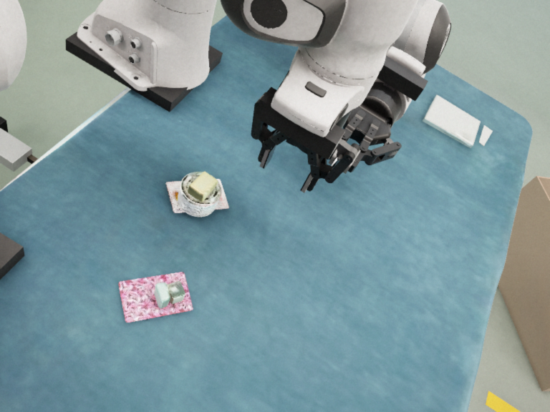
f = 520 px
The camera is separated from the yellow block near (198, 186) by 28.4 inches.
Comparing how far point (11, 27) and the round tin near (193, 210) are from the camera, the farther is the round tin near (193, 210).
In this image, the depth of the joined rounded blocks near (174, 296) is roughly 25.8 inches.
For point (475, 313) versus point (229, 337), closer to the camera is point (229, 337).
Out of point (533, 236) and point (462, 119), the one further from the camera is point (533, 236).
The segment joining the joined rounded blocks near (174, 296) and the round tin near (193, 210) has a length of 5.4 inches.
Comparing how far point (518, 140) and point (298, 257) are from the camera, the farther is point (518, 140).
